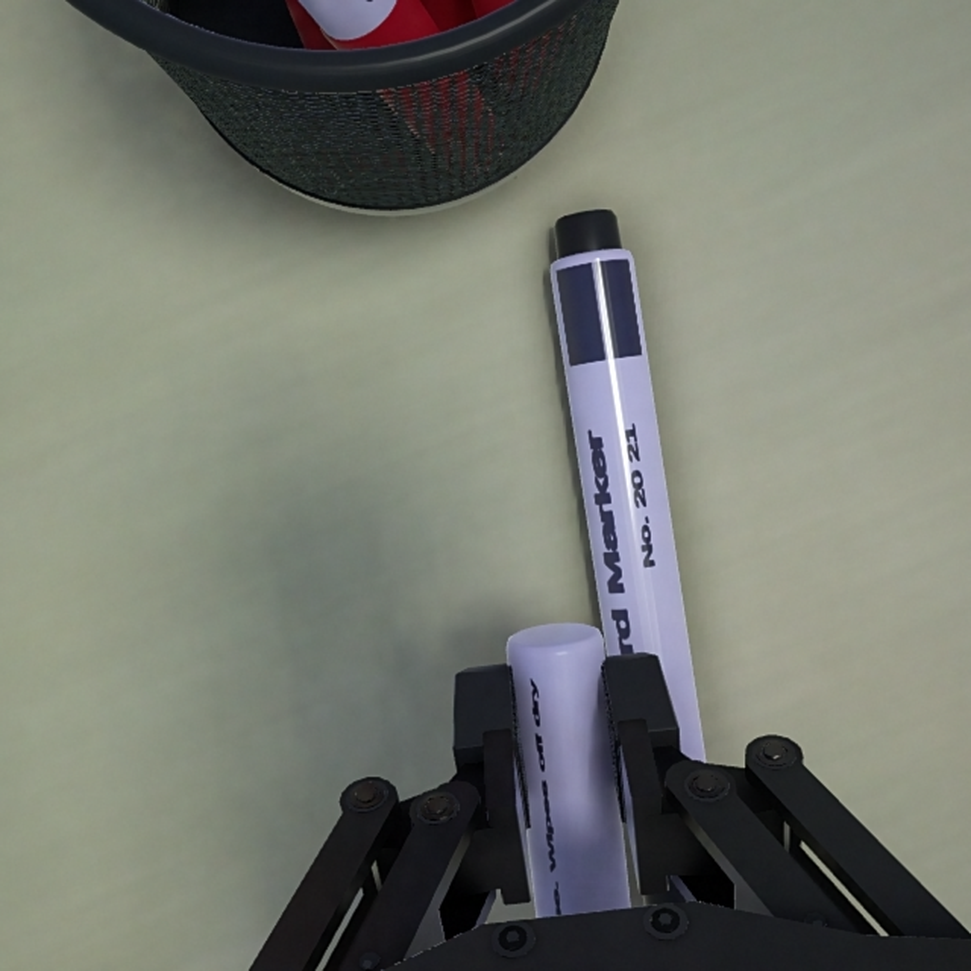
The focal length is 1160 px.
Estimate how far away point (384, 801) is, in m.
0.150
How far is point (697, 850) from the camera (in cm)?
15.0
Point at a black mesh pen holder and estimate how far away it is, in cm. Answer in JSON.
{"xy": [237, 47], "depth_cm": 12.5}
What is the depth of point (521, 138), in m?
0.196
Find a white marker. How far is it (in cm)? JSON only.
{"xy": [607, 404], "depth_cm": 21.3}
